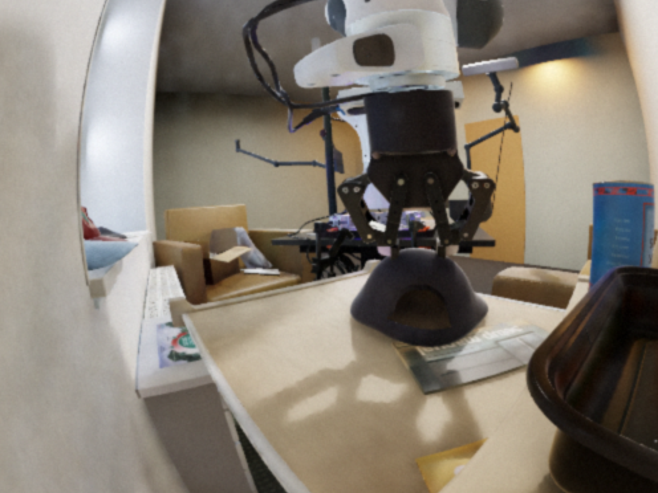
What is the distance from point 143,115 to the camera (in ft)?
3.916

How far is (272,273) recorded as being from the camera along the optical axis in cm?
160.1

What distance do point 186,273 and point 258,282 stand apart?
0.420 meters

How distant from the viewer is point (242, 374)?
21.1cm

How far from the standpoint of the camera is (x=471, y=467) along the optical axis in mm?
74

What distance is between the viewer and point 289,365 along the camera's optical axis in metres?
0.227

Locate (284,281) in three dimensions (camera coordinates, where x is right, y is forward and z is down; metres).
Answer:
(-0.247, 1.588, 0.196)

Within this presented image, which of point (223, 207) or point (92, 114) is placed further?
point (223, 207)

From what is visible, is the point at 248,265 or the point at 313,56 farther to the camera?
the point at 248,265

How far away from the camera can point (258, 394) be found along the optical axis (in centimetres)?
18.5

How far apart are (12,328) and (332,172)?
111.5 cm

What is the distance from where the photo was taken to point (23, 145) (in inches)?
3.14

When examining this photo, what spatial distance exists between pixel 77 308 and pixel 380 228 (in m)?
0.269

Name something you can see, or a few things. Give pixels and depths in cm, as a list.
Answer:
- light blue cap (101,251): 24.9 cm
- dark blue cap (425,269): 23.7 cm

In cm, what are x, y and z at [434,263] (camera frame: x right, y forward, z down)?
(9.2, 24.2, 1.4)

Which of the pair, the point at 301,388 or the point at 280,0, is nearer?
the point at 280,0

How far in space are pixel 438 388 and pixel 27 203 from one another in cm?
27.4

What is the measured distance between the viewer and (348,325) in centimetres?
30.6
